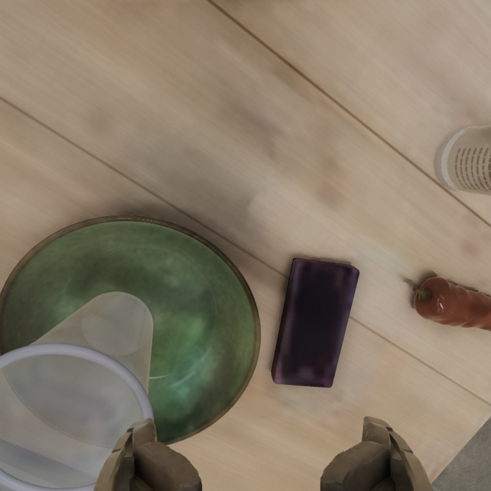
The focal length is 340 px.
More than 8 centimetres wide: is that true of the dark purple rectangular block? Answer: No
Camera distance of the reddish-brown pepper at x=459, y=309 in cm? Answer: 32.0
What's the biggest dimension of the dark purple rectangular block in cm? Answer: 12.9
Distance of the dark purple rectangular block at x=319, y=312 relative to the reddish-brown pepper at x=459, y=309 in cm? Answer: 13.3
Guess how far the dark purple rectangular block is from the lens. Answer in cm. Answer: 32.1
